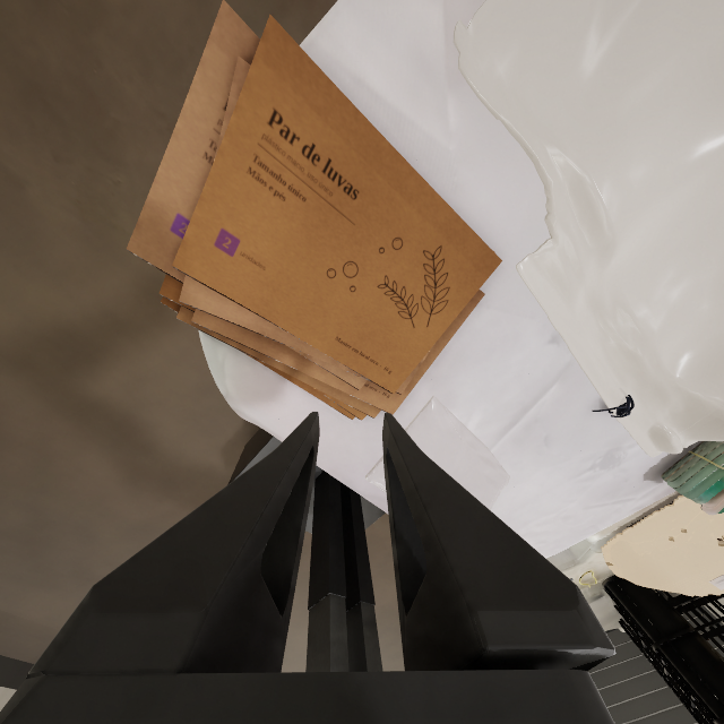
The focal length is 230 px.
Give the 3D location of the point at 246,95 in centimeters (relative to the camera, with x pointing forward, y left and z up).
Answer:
(11.2, 5.6, 12.9)

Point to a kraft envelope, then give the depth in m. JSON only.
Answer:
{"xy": [295, 229], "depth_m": 0.138}

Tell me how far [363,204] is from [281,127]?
54 mm

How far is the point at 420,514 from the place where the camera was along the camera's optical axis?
0.053 metres

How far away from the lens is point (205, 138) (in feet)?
0.393

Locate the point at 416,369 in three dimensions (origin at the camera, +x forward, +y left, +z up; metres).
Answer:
(0.189, -0.045, -0.006)

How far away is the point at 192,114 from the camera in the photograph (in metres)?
0.115

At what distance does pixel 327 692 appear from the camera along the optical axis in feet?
0.087

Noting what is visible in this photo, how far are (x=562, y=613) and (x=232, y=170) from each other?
0.191 meters

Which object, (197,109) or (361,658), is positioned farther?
(361,658)

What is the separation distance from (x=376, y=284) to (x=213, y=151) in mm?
112

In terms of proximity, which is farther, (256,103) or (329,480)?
(329,480)

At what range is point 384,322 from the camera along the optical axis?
6.62 inches

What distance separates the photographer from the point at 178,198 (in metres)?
0.128

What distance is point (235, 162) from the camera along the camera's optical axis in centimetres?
12.2

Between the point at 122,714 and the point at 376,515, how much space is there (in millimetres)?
1142

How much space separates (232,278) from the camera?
0.474 feet

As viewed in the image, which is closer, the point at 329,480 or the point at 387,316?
the point at 387,316
